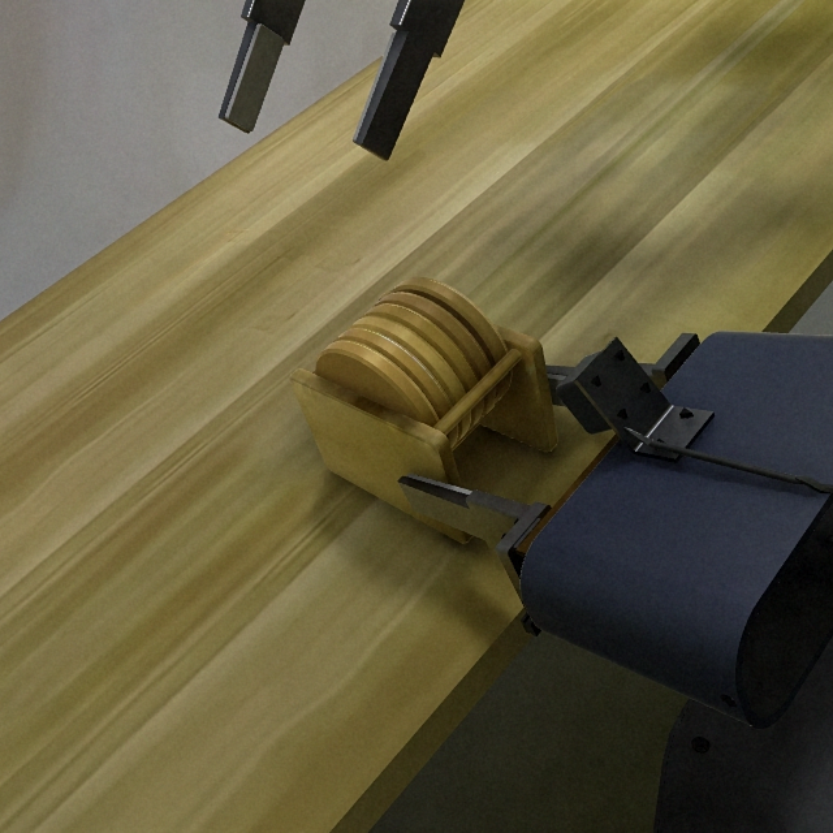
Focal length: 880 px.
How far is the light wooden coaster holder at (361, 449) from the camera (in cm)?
46.7
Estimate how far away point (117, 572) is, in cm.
48.0
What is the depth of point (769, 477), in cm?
28.3
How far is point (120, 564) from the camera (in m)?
0.48
